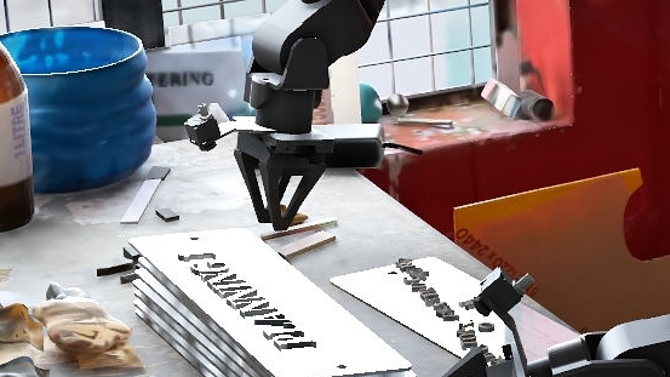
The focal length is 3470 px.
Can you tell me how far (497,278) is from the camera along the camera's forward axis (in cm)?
257.3

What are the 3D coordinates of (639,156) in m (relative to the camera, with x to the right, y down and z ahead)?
(0.352, -0.036, 4.027)

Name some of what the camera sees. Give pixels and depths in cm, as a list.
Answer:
- white sign (307, 316): 302.6 cm

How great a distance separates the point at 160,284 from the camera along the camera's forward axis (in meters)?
3.216

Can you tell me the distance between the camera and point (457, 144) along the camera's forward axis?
3.938 metres

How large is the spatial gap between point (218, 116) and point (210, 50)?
4.33 inches

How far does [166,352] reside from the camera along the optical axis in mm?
3166

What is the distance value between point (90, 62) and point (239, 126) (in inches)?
15.68

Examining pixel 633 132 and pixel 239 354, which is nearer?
pixel 239 354

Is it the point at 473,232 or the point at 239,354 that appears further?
the point at 473,232

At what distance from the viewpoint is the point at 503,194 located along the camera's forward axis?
3976 mm

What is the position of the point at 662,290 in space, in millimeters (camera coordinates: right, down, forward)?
(373, 116, 3961)

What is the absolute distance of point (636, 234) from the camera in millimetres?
4053

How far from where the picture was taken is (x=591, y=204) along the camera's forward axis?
153.04 inches

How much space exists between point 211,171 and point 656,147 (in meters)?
0.605

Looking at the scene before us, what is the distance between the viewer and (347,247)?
3430 mm

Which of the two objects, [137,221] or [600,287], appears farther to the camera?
[600,287]

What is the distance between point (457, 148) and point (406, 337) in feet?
2.595
